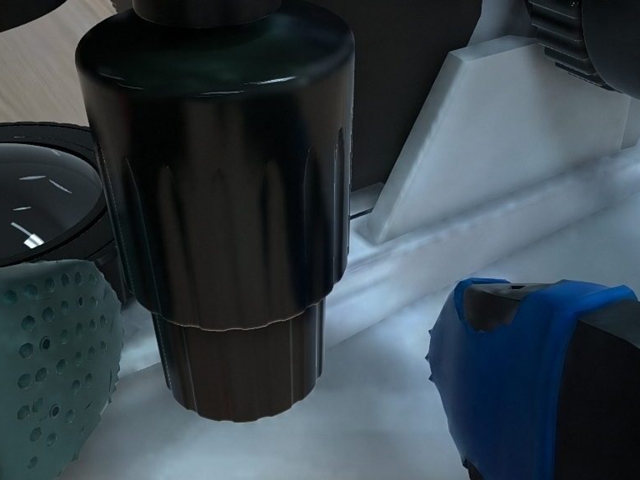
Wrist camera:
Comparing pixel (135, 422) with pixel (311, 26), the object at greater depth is pixel (135, 422).
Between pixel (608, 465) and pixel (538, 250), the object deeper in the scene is pixel (538, 250).
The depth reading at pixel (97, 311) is 10.2 centimeters.
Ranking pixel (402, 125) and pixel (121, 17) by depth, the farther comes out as pixel (402, 125).
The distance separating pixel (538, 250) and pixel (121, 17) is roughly 12.0 centimeters.
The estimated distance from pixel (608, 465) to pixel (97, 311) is 6.3 centimeters.
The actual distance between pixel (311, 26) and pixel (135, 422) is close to 8.4 centimeters.
